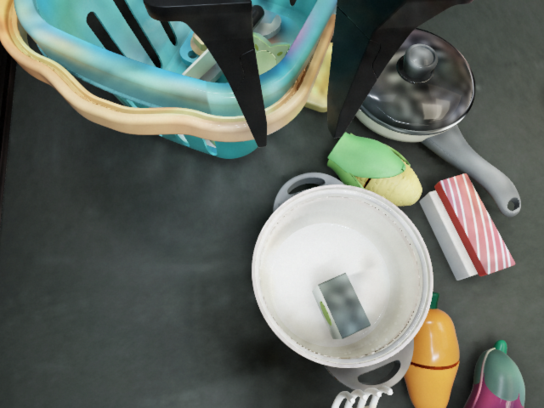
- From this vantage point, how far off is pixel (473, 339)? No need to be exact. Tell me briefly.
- Approximately 10 inches.
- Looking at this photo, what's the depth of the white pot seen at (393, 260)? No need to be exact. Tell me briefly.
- Maybe 11 inches.
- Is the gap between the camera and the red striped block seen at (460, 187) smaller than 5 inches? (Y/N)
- N.
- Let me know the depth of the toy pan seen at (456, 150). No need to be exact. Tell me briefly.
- Roughly 12 inches.
